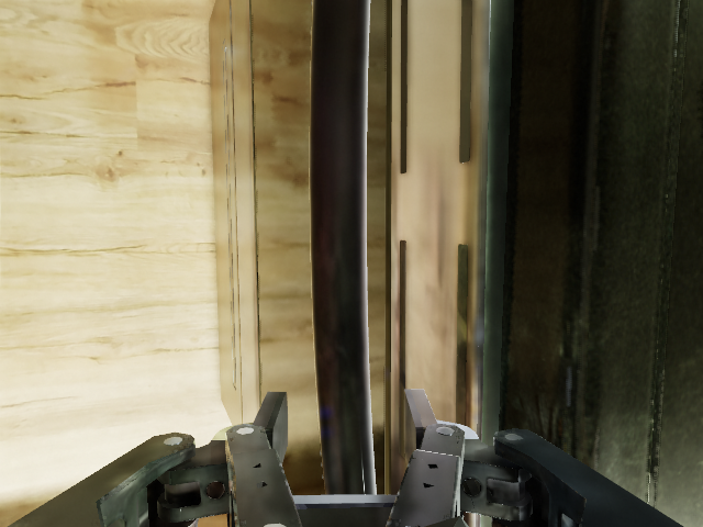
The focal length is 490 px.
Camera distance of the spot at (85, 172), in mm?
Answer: Close to 911 mm.
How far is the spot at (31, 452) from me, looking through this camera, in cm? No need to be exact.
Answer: About 92 cm from the camera.
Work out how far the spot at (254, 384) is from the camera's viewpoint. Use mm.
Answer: I'd estimate 689 mm.
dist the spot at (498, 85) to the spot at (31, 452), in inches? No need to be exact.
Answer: I'd say 41 in.
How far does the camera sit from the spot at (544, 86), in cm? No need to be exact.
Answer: It's 18 cm away.
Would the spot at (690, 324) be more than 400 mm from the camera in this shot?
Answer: Nope
